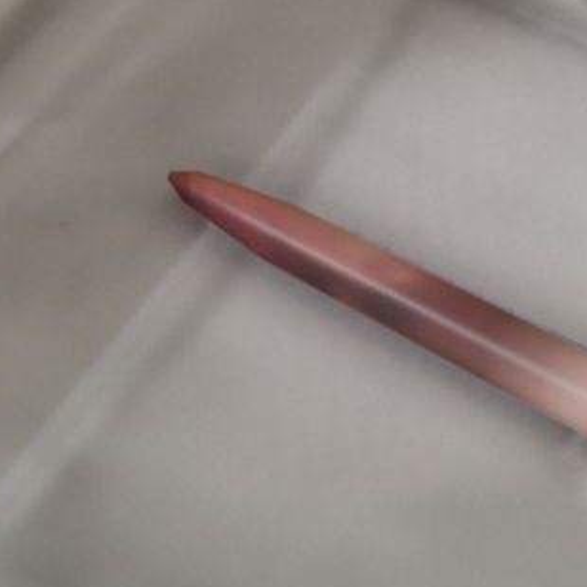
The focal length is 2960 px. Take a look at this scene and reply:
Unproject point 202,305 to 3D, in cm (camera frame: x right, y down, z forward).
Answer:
(-1.0, 0.1, 32.7)

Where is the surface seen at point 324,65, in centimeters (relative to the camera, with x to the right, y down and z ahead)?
(0.4, -2.7, 35.3)

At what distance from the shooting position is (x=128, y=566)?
0.303 m

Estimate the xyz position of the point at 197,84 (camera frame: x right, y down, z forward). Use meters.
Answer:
(-0.011, -0.025, 0.350)

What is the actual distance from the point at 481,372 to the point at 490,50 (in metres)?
0.054

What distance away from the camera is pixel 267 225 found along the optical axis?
32.8 cm

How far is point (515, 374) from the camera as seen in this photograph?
314mm

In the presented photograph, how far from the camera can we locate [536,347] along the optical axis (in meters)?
0.314

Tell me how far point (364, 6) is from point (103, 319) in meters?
0.059

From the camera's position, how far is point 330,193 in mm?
339

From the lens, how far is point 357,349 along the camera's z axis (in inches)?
12.74

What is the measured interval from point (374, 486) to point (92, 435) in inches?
1.20

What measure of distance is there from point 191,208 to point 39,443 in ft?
0.123

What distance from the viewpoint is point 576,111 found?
0.349 metres

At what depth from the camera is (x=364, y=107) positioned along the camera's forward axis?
0.349 metres

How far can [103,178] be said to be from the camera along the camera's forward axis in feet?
1.114
